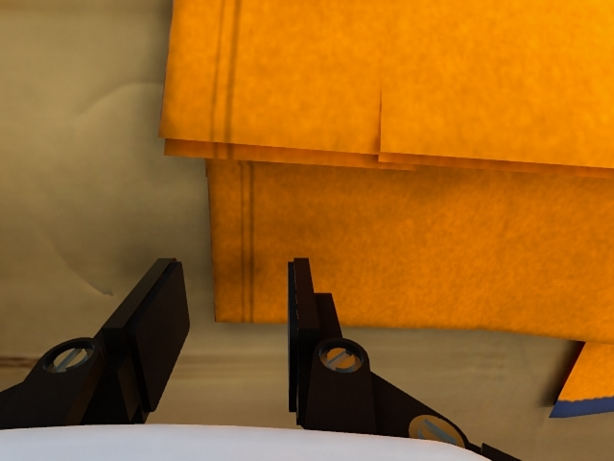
- How far does point (489,228) lie from the point of view of this shot (inches)?
- 5.9 inches.
- Point (162,119) and point (341,51): distance (inches)?
- 2.1 inches.
- From this vantage point, how far off is point (480,233) (inches)?
- 5.9 inches.
- Checking: how far is point (341,51) from my camera right now (inches)?
- 3.5 inches.
- Estimate how far from the lens point (590,263) is. I need it in inches.
- 6.0 inches.
- point (110,211) vs point (202,133), which is further away
- Point (110,211).
- How far into the scene is point (162,119), counting from the camera (inches)?
- 3.3 inches.
